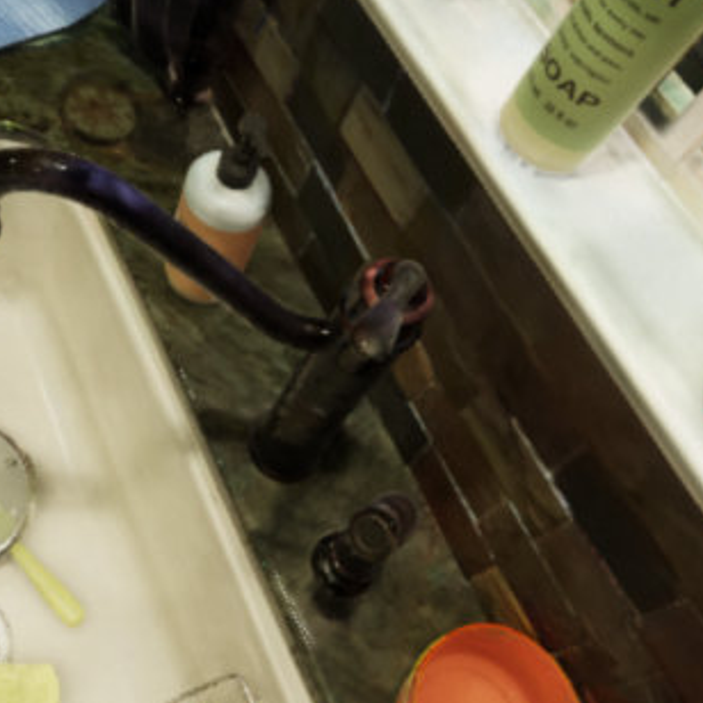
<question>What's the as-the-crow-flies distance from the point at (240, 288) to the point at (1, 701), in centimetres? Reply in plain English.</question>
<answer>Approximately 44.3 centimeters.</answer>
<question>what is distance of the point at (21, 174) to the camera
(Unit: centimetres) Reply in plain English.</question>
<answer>Close to 40.9 centimeters.</answer>
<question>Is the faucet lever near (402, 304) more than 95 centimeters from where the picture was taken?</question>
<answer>no</answer>
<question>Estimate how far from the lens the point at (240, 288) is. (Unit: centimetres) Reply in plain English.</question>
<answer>49.5 centimeters from the camera.</answer>
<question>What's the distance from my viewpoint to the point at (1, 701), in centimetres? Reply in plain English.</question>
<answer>It's 71.3 centimeters away.</answer>
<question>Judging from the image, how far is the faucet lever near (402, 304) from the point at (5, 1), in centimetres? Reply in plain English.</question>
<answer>The distance is about 59.6 centimeters.</answer>
